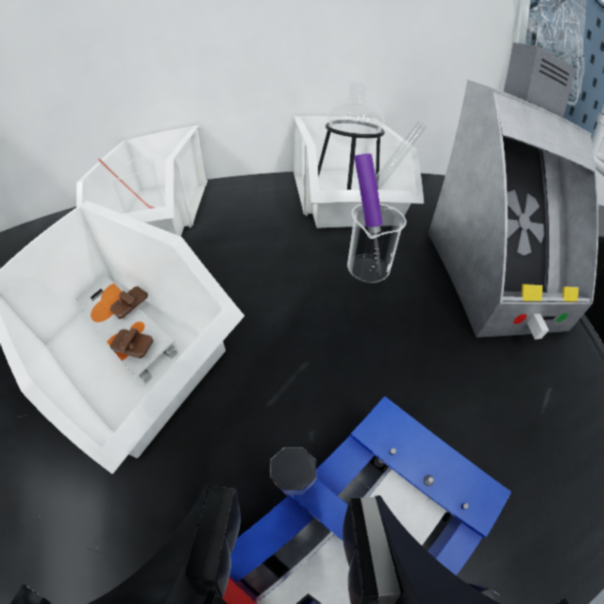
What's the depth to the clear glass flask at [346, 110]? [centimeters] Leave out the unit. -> 30.3
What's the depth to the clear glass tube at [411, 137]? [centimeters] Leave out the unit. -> 31.8
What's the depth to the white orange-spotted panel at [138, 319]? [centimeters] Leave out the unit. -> 25.3
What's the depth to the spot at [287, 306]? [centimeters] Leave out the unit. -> 29.8
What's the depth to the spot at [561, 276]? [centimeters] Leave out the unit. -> 27.8
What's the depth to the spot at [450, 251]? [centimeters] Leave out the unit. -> 32.6
